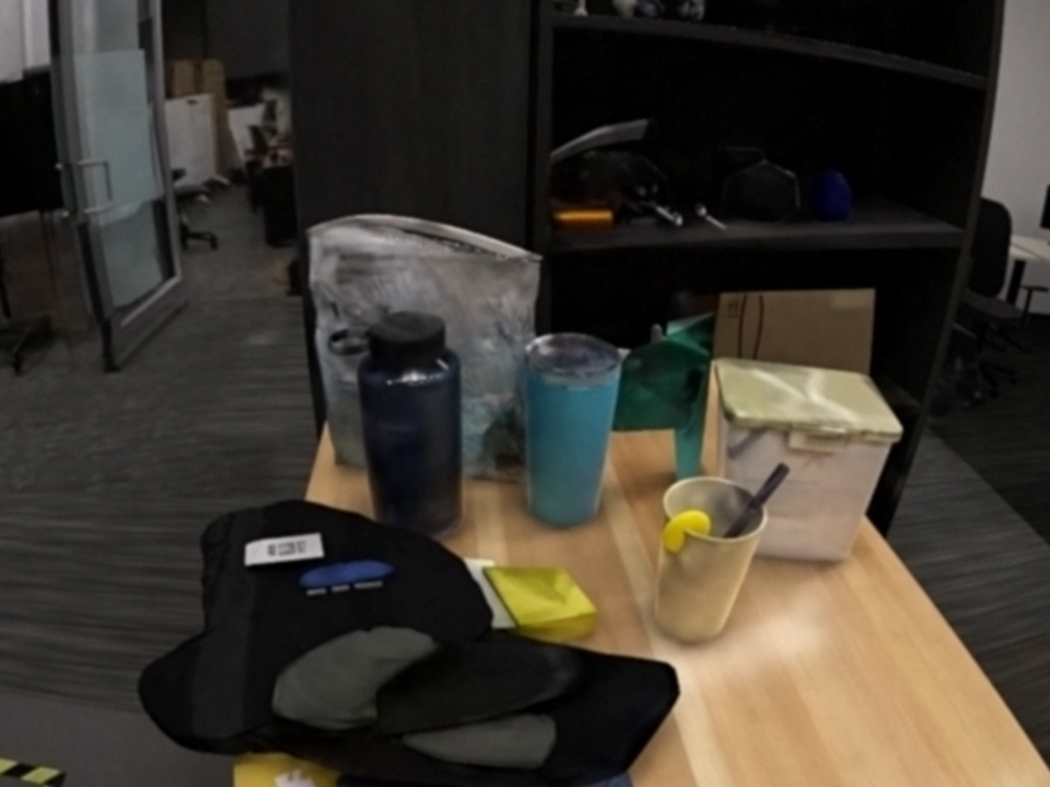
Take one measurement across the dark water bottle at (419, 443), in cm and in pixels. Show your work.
True size ~ 8.9 cm
Edge pixels: (363, 445), (462, 443)
Apparent size = sqrt((462 - 363)**2 + (445 - 443)**2) = 99 px
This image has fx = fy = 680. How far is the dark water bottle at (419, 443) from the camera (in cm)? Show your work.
Distance = focal length * true size / apparent size = 680 * 8.9 / 99 = 61.1 cm
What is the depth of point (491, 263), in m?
0.62
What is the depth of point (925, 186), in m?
1.37
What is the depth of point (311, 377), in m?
1.13
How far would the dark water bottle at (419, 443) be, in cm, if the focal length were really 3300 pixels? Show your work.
Distance = focal length * true size / apparent size = 3300 * 8.9 / 99 = 296.7 cm
